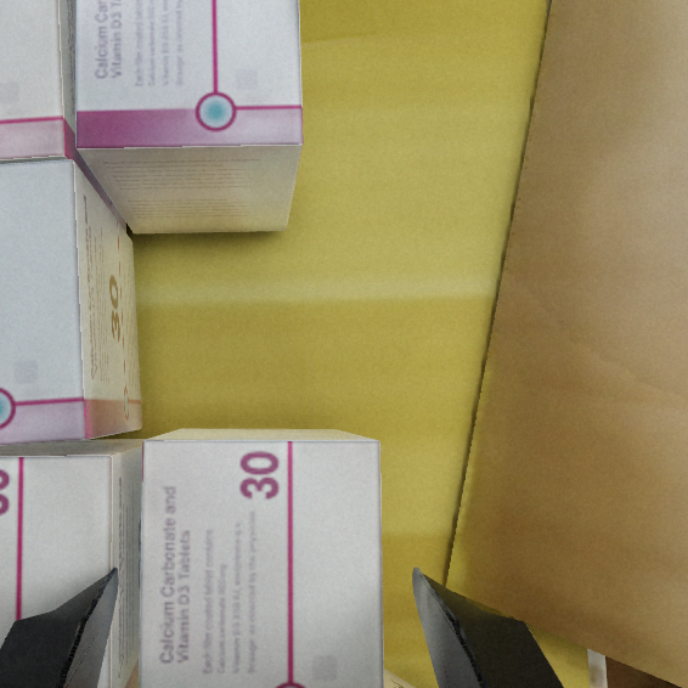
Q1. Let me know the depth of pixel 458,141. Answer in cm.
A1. 29.0 centimeters

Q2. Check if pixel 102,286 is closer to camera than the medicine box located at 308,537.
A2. no

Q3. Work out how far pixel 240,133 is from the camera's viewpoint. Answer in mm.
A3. 187 millimeters

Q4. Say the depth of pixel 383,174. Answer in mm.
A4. 286 millimeters

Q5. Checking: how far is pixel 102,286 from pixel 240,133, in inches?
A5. 2.2 inches

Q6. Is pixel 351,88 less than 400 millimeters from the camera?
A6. yes

